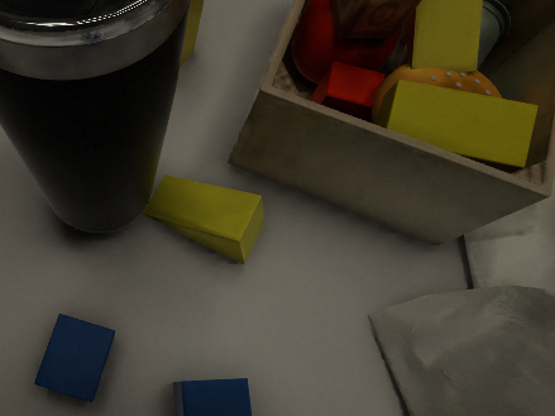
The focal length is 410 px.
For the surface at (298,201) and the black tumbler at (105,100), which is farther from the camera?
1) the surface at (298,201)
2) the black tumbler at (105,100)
1
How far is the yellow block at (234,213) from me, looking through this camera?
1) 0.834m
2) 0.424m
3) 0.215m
3
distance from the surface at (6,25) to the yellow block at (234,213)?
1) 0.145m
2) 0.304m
1
